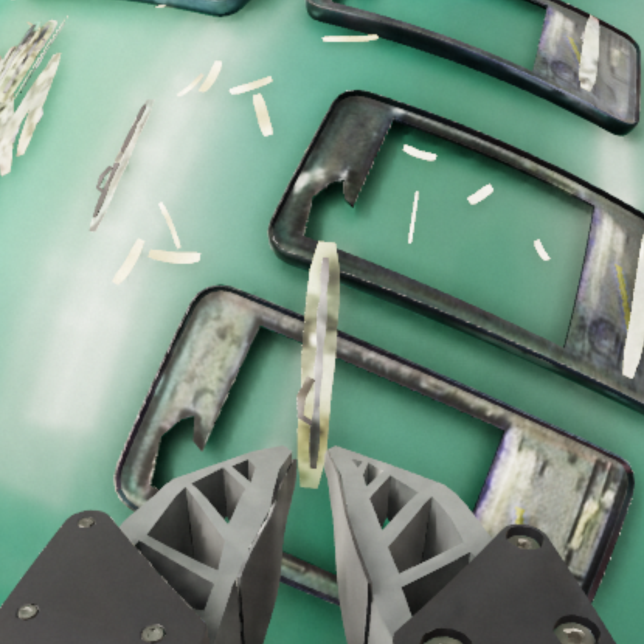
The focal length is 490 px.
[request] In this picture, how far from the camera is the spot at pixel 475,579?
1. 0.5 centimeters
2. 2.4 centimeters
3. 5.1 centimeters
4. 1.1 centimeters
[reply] 3
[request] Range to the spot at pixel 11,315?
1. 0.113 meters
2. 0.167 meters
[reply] 2
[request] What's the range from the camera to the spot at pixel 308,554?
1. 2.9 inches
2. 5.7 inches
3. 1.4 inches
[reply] 2
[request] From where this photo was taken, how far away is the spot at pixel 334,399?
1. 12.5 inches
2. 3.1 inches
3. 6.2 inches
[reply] 3
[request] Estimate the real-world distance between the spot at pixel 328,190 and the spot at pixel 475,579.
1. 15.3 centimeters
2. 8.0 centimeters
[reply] 1
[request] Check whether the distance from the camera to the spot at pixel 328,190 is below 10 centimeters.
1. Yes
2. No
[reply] 2
